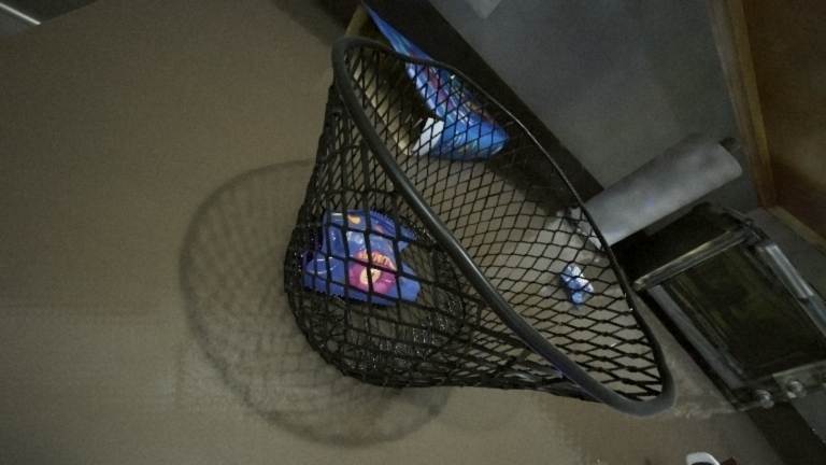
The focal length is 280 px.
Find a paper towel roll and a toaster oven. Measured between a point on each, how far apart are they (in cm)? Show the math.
Paper towel roll: at (612, 207), depth ~ 68.7 cm
Toaster oven: at (707, 308), depth ~ 72.3 cm
Offset across the image ~ 37.0 cm
Depth offset = 72.3 - 68.7 = 3.6 cm
Straight-line distance = sqrt(offset across the image**2 + depth offset**2) = sqrt(37.0**2 + 3.6**2) = 37.2 cm
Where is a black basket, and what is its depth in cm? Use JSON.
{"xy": [536, 342], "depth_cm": 5.1}
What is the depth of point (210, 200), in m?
0.143
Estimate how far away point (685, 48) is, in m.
0.575
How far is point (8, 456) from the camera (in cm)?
7.1
